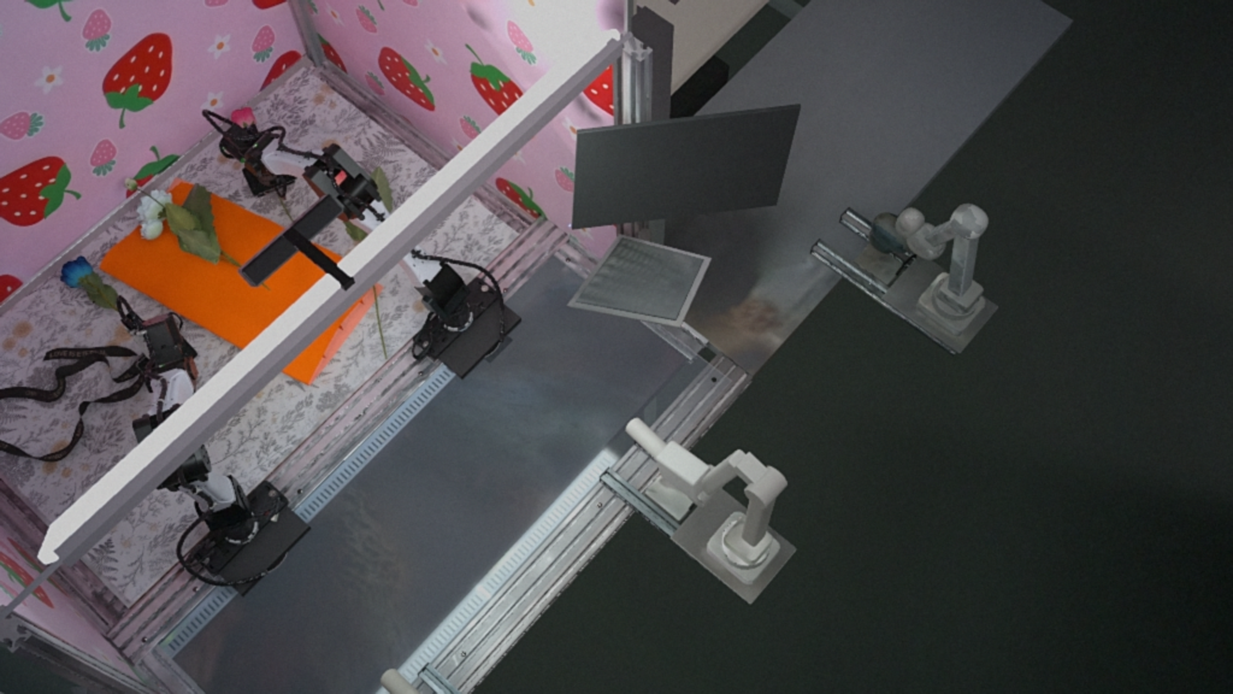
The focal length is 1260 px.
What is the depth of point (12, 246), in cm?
268.1
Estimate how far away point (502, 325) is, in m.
2.650
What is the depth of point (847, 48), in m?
3.004
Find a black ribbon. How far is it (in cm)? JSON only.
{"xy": [52, 395], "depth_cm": 262.6}
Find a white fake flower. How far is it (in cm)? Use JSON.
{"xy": [202, 235], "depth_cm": 274.1}
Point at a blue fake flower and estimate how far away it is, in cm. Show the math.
Location: (75, 278)
Opposite edges: (66, 262), (111, 308)
Apparent size = √((111 - 66)² + (308 - 262)²) = 64 px
Physical size ≈ 13.2 cm
Depth = focal length × physical size / apparent size = 1260 × 13.2 / 64 = 259.9 cm
